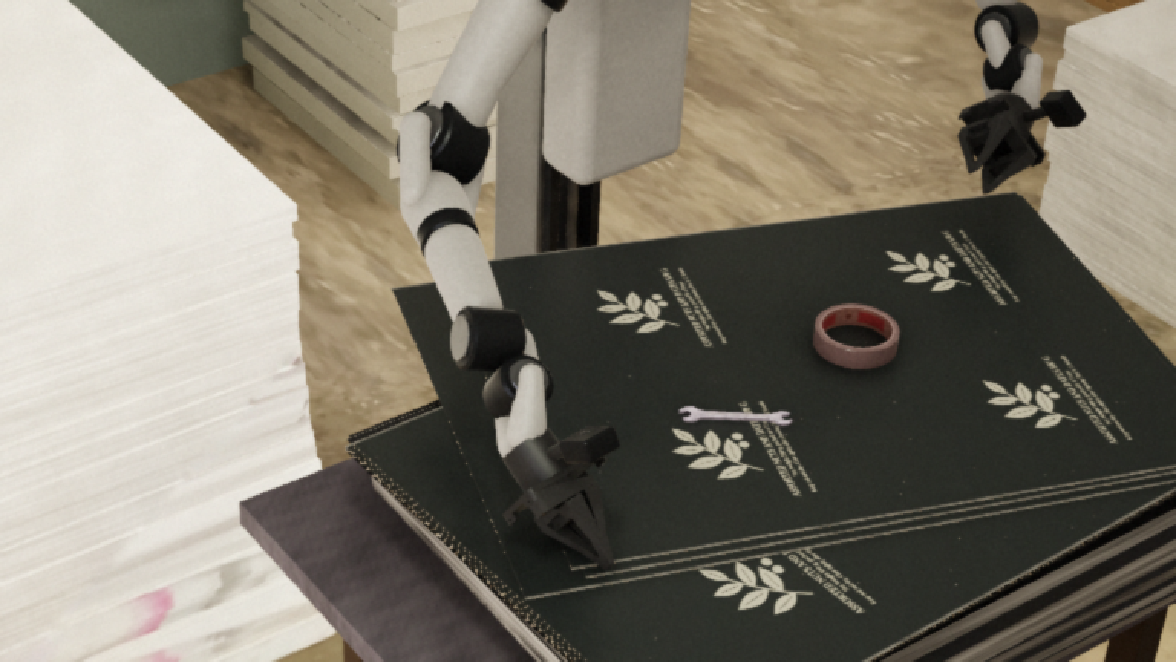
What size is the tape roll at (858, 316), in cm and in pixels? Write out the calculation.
Real size ≈ 9.4 cm
Opposite edges: (815, 330), (898, 342)
Size in pixels = sqrt((898 - 815)^2 + (342 - 330)^2) = 84 px
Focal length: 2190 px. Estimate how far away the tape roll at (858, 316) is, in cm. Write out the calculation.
Distance = focal length * real size / size in pixels = 2190 * 9.4 / 84 = 245.1 cm
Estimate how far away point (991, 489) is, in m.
2.267
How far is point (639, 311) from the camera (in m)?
2.509
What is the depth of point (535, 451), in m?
2.132
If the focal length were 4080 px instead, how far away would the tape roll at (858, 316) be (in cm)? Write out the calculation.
Distance = focal length * real size / size in pixels = 4080 * 9.4 / 84 = 456.6 cm
